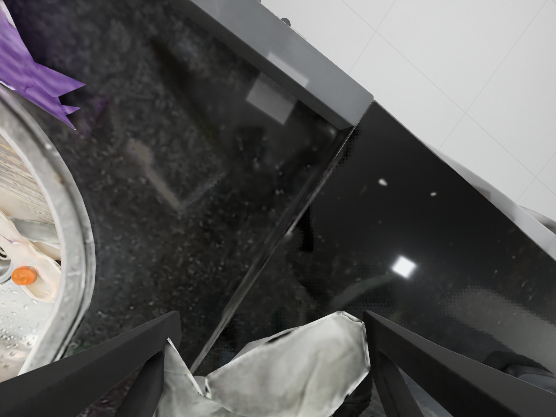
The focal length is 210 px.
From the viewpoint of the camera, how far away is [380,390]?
0.076 m

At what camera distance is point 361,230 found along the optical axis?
5.18 inches

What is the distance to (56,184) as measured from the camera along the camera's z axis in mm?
121

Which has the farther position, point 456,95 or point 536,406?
point 456,95

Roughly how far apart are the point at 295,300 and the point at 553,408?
0.110 m

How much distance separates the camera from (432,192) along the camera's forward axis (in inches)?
5.16

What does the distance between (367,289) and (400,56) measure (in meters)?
1.264

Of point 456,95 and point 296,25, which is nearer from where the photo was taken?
point 296,25

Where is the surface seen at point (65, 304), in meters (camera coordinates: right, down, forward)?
(-0.136, 0.062, 0.137)

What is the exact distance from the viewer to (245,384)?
0.065 metres

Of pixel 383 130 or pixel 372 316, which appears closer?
pixel 372 316

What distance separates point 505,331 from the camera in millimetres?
164

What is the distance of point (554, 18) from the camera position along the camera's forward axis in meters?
1.046

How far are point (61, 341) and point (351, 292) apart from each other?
195mm

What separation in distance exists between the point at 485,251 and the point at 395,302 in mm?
70

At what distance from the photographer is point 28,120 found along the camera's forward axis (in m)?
0.113

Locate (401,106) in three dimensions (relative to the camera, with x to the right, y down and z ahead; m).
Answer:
(0.609, -0.504, 1.058)
